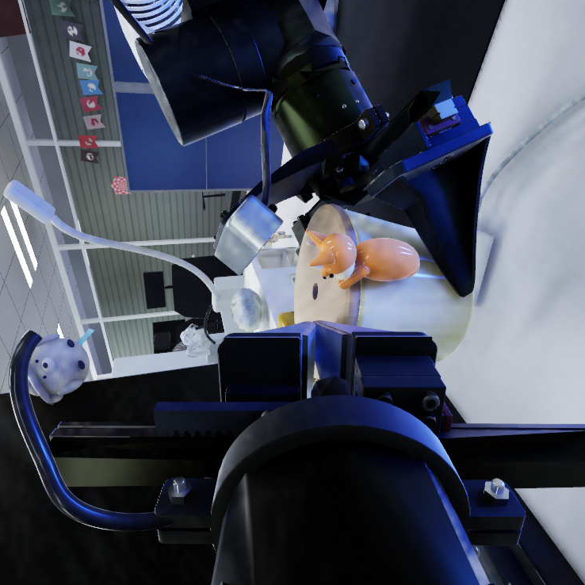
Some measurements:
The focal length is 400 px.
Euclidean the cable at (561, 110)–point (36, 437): 12.2 in.
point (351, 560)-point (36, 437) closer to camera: Point (351, 560).
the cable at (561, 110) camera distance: 9.8 in.
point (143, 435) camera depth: 4.8 in.
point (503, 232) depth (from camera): 12.5 in.
